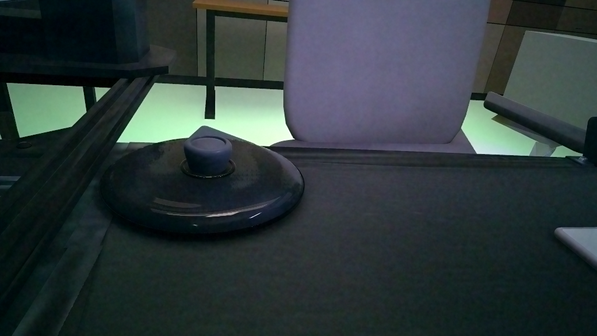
Which sits closer to the camera, the black round lid at (189, 169) or pixel (100, 275), in this frame? Use a full sentence.
Comparing the black round lid at (189, 169) and pixel (100, 275), the smaller distance from the camera belongs to pixel (100, 275).

Which sits closer to the camera, pixel (90, 324) or pixel (326, 265), in this frame? Use a full sentence.
Comparing pixel (90, 324) and pixel (326, 265), the smaller distance from the camera belongs to pixel (90, 324).

Which sits closer to the camera, pixel (330, 182) or pixel (514, 322), in this frame? Use a full sentence.
Comparing pixel (330, 182) and pixel (514, 322), the smaller distance from the camera belongs to pixel (514, 322).

Which sits closer to the camera, pixel (526, 324) or pixel (323, 206), in this frame? Use a full sentence.
Comparing pixel (526, 324) and pixel (323, 206), the smaller distance from the camera belongs to pixel (526, 324).

how far is it the black round lid at (189, 169) to pixel (326, 265)
A rough figure will do. Use a full sentence.
The black round lid at (189, 169) and pixel (326, 265) are 10 centimetres apart.

Now find how far pixel (526, 324) is from pixel (90, 324). A rough figure will do. Use a full sentence.
A straight line from pixel (90, 324) to pixel (526, 324) would be 17 centimetres long.

Next, the distance between pixel (323, 206) and pixel (330, 182). A rough figure will do. Tell me briefly.
Straight-line distance, pixel (323, 206) to pixel (330, 182): 3 centimetres.

